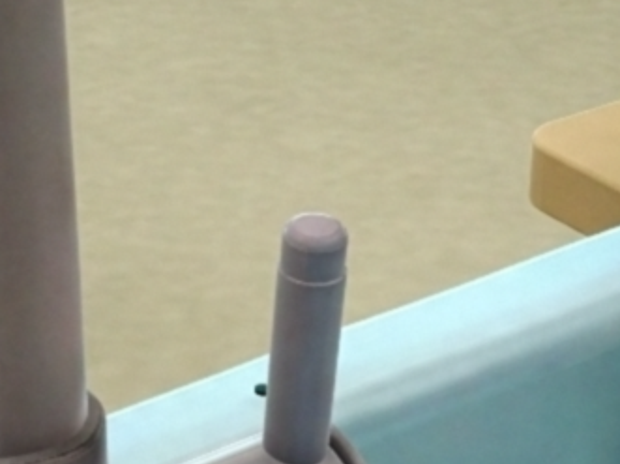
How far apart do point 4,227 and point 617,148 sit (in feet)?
1.789

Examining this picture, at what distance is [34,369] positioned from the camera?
29.2 centimetres

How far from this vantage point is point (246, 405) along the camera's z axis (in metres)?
0.447

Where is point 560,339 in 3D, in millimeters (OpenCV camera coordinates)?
(45, 19, 474)

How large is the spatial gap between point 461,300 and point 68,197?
7.94 inches

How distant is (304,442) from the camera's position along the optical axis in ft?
1.075

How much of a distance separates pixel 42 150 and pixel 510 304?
0.689ft

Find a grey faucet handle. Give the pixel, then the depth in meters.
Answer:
(298, 401), 0.324 meters

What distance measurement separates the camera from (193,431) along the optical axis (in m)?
0.439

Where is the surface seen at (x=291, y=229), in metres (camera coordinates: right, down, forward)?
(-0.002, 0.000, 0.315)

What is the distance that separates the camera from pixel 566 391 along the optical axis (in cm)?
47.5

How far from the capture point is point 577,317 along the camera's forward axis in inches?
18.83

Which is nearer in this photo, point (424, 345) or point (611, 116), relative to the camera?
point (424, 345)

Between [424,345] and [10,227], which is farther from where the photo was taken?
[424,345]

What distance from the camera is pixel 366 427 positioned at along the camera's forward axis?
44.8 cm

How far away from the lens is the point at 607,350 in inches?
18.87

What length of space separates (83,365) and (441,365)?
0.168m
